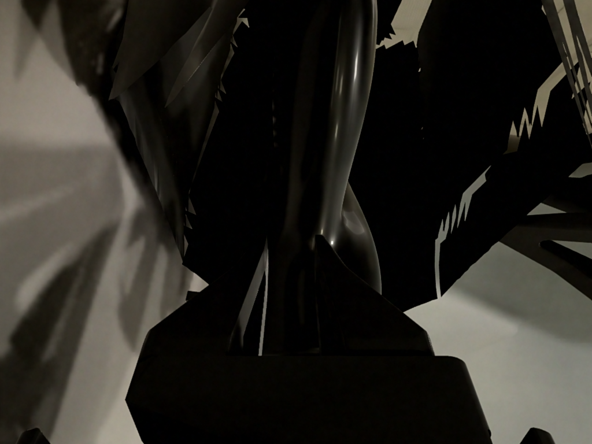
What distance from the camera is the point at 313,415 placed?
0.081 meters

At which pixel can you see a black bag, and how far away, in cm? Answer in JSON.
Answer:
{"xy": [409, 190], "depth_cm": 26.7}

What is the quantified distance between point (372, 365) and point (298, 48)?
0.267ft

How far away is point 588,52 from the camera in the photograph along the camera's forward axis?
0.219ft

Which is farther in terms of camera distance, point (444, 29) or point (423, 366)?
point (444, 29)

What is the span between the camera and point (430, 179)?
25.4 centimetres

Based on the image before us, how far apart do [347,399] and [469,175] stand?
5.76 inches

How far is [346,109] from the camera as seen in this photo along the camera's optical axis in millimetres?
124

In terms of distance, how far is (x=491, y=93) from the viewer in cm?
18.4

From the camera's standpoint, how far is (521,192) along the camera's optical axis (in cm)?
15.5

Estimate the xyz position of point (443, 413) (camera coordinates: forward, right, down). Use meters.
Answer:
(0.079, 0.028, 0.036)

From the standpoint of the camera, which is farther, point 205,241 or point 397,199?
point 397,199

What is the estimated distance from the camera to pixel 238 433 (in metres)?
0.080

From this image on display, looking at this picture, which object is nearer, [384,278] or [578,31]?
[578,31]

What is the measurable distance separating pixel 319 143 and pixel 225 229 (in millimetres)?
139

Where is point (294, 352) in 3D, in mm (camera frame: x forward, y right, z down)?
(184, -1, 57)

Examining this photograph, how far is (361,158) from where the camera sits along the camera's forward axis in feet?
1.028

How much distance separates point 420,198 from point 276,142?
0.136 metres
